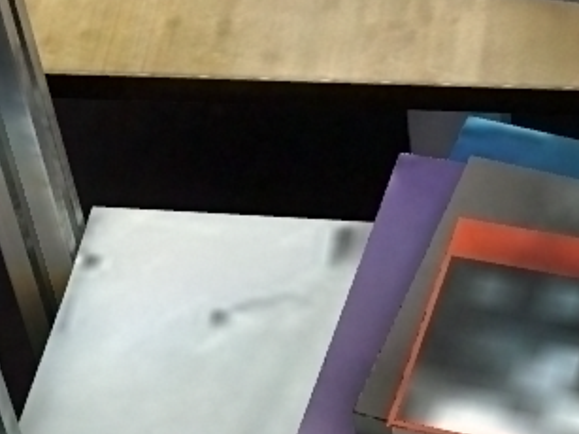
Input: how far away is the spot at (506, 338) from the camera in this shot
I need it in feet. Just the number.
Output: 3.5
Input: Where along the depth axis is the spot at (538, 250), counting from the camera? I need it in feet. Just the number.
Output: 3.6
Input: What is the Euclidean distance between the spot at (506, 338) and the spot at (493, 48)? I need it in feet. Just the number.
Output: 1.0
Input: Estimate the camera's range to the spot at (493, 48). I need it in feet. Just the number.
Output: 4.4
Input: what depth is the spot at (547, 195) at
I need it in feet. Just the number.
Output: 3.9
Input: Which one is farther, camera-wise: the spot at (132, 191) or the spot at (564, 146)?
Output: spot at (132, 191)
